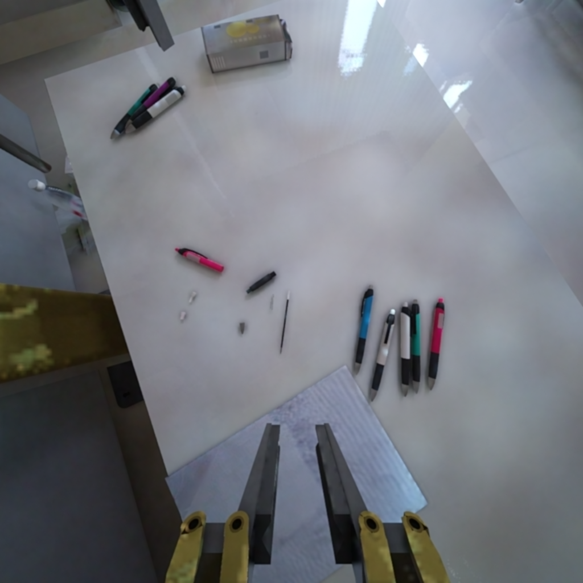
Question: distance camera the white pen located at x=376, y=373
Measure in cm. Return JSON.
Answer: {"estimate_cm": 25.4}

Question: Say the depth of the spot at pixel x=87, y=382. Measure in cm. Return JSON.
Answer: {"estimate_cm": 49.4}

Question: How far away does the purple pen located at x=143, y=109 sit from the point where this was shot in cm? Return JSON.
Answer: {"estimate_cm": 31.2}

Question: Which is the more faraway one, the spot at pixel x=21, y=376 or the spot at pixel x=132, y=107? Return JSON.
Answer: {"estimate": "spot at pixel x=132, y=107"}

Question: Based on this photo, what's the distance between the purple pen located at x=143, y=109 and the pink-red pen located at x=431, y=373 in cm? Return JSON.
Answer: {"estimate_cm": 65.4}

